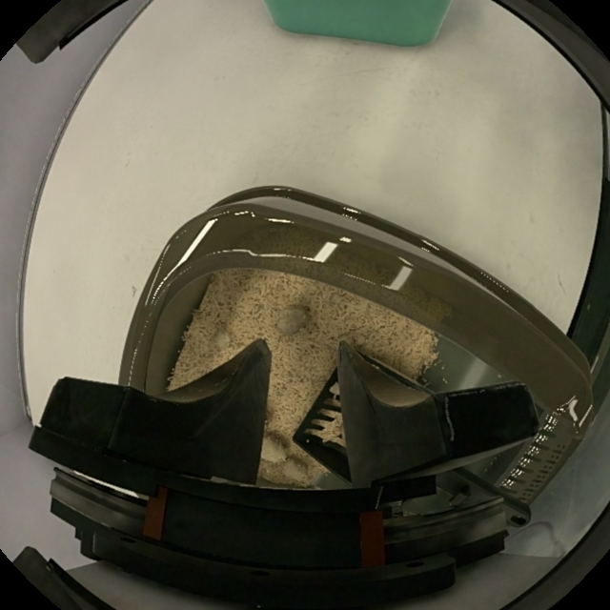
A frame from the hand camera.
Input: From where this photo was taken, how far away is the point at (322, 317)? Give it in cm. Leave out the unit.
Output: 19.8
Input: Any idea how far the black slotted litter scoop at (329, 457) is from the point at (124, 215)? Give it in cm. Leave out the unit.
Output: 30.9
Input: Give me the depth of the black slotted litter scoop at (329, 457). Give it in cm. Leave out the unit.
Output: 20.2
Input: Does the point at (372, 515) or the point at (449, 131) sit farther from the camera?
Output: point at (449, 131)
Input: how far away is the point at (357, 415) from the camera in this shot
Give it in cm. Leave out the unit.
Output: 9.4
Input: depth from camera for the point at (63, 218)
Give it in cm. Leave out the unit.
Output: 24.6
Input: Not the pixel distance, the real one: how far is the point at (372, 515) from the point at (322, 317)? Give it in cm. Leave out the unit.
Output: 17.4
Input: Where along the depth axis is the point at (395, 132), counting from the camera? Give it in cm. Leave out the unit.
Output: 18.4
